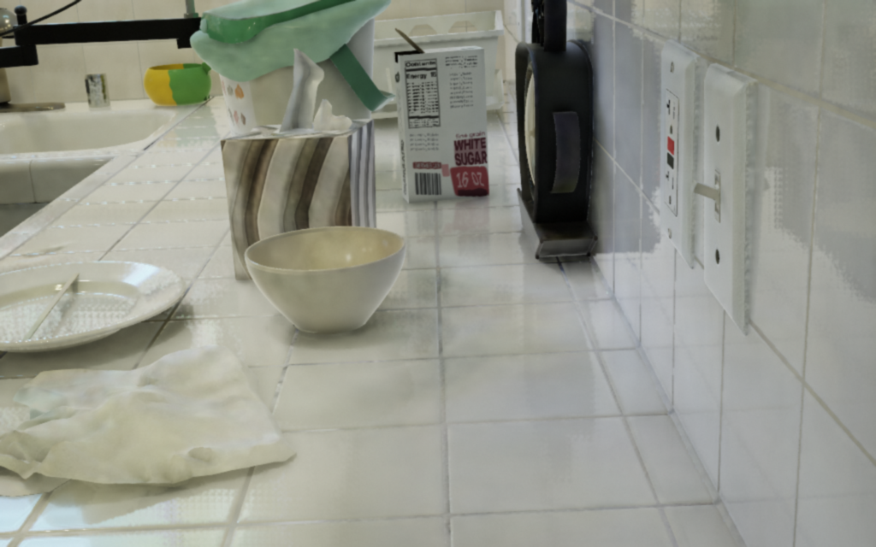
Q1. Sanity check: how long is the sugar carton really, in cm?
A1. approximately 17.2 centimetres

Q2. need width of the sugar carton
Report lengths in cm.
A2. approximately 10.1 centimetres

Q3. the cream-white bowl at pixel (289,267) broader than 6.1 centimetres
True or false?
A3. true

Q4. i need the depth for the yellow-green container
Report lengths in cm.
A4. approximately 207.2 centimetres

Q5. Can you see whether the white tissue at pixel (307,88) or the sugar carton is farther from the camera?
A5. the sugar carton

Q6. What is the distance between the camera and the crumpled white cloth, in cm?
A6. approximately 68.3 centimetres

